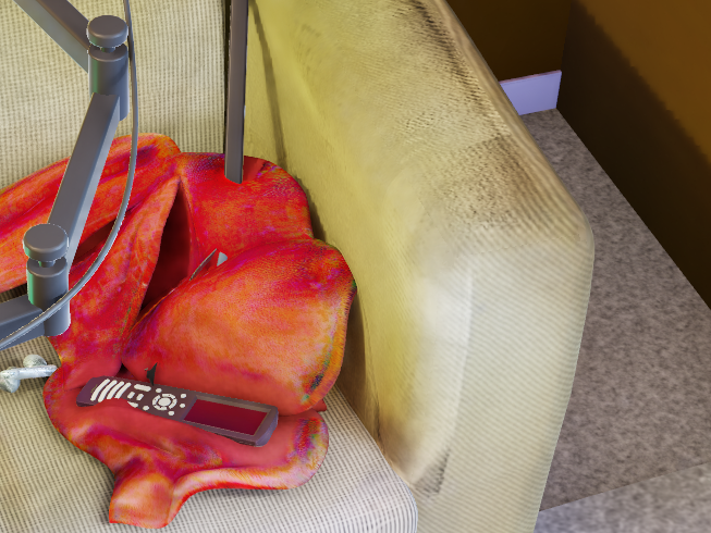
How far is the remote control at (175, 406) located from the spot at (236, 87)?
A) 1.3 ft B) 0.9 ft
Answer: A
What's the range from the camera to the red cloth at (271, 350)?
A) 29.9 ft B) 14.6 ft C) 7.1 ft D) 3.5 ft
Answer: C
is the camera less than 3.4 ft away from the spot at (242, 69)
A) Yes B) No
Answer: B
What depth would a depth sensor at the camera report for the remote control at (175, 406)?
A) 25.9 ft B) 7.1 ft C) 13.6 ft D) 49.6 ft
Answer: B
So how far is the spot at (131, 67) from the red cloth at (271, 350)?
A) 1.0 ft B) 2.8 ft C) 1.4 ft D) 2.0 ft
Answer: B
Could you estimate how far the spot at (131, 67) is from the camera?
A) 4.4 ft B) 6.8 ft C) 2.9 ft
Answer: A
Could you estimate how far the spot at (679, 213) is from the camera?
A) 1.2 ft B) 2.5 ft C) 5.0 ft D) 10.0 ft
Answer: D
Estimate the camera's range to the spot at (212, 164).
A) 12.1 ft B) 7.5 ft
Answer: B
